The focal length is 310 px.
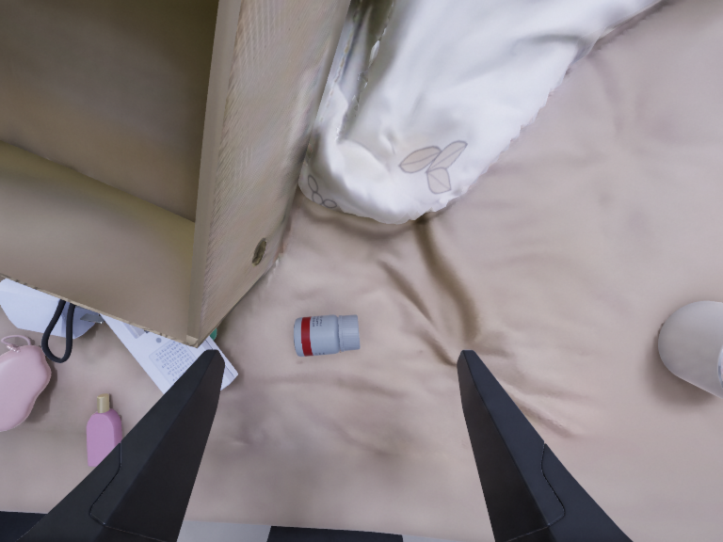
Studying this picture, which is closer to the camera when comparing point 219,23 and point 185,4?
point 219,23

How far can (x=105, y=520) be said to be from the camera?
6.8cm

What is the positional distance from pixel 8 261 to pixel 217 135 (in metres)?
0.152

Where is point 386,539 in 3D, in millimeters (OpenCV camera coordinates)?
(26, 282, 329)

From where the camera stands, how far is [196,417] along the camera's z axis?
0.322ft

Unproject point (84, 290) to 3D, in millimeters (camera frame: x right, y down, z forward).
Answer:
(-145, 10, 164)

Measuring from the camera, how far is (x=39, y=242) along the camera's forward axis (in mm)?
177

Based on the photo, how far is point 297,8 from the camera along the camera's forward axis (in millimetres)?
113

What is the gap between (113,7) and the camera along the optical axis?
0.177 meters

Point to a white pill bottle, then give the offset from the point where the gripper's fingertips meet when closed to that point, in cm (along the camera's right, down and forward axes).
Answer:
[315,337], offset (-2.5, 1.7, 11.2)

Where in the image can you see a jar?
[698,350]

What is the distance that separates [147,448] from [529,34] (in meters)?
0.261

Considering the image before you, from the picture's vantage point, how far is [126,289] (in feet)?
0.567

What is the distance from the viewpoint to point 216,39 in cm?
9.0

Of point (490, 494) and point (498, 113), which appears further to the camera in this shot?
point (498, 113)

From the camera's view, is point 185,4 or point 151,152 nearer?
point 185,4

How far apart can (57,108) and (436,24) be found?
25.1 centimetres

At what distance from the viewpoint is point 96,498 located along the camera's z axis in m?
0.072

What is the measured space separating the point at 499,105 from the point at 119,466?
24.5 centimetres
